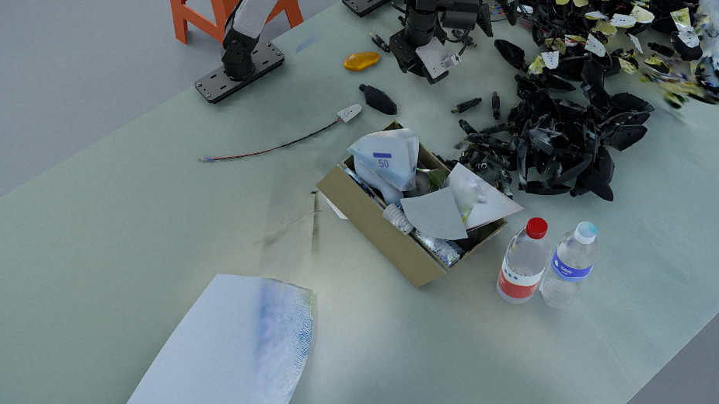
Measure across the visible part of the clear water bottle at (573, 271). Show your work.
Physical size ≈ 6.0 cm
Endpoints: (550, 262), (586, 277)
Size in pixels = √((586 - 550)² + (277 - 262)²) = 39 px
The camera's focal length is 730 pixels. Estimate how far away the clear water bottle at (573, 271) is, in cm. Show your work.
Depth = focal length · physical size / size in pixels = 730 · 6.0 / 39 = 112.3 cm
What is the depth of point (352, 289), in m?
1.322
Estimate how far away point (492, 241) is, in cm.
135.0
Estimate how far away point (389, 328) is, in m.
1.279
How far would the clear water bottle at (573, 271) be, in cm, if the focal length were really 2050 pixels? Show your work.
Depth = focal length · physical size / size in pixels = 2050 · 6.0 / 39 = 315.4 cm
